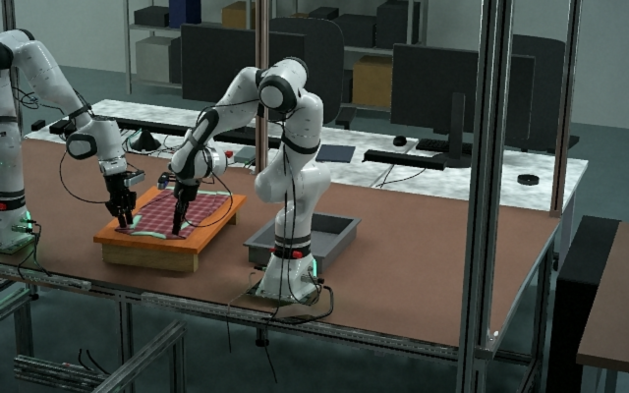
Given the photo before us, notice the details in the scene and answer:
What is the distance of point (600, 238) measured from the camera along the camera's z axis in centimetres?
432.7

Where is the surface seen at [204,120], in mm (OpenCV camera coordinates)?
(-327, -228, 3406)

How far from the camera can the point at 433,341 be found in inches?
129.09

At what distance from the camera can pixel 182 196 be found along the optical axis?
11.915ft

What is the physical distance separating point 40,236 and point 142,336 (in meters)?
1.083

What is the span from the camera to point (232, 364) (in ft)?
15.443

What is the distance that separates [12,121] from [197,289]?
88.6 centimetres

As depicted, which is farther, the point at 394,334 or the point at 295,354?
the point at 295,354

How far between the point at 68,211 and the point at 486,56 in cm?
190.6

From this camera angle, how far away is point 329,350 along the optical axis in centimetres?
484.5

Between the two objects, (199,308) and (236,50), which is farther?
(236,50)

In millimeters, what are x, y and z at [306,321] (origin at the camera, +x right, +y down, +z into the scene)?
(-25, 371, 3378)

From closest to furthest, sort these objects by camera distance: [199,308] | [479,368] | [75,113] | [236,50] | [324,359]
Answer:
[479,368]
[199,308]
[75,113]
[324,359]
[236,50]

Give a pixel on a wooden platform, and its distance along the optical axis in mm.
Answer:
[144, 247], 3696 mm

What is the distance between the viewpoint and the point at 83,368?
3387 mm

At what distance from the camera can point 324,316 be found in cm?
339.6

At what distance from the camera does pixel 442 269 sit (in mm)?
3767

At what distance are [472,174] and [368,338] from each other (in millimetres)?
620
